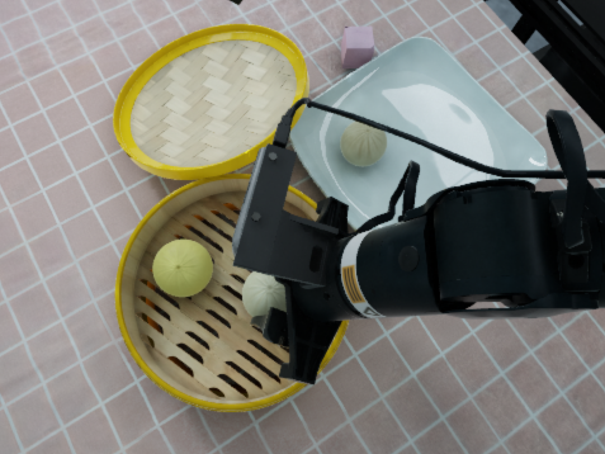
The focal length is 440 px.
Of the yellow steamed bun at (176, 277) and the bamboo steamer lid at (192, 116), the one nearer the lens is the yellow steamed bun.
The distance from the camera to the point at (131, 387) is 43 cm.
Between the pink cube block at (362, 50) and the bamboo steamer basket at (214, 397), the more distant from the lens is the pink cube block.
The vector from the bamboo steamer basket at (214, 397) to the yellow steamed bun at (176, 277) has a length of 12 cm.
